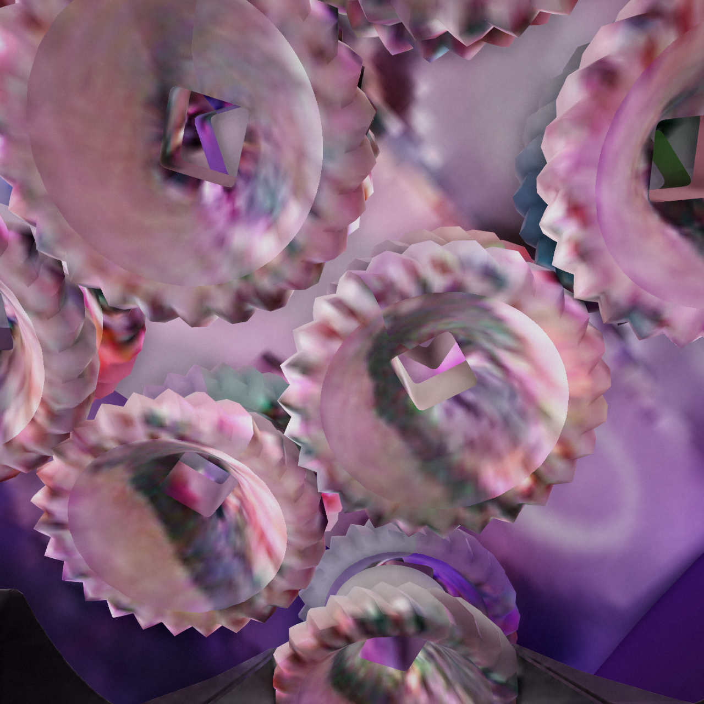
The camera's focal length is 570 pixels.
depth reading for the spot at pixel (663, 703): 8.4 cm
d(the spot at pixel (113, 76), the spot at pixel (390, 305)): 5.9 cm
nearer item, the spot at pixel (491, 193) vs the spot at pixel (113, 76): the spot at pixel (113, 76)
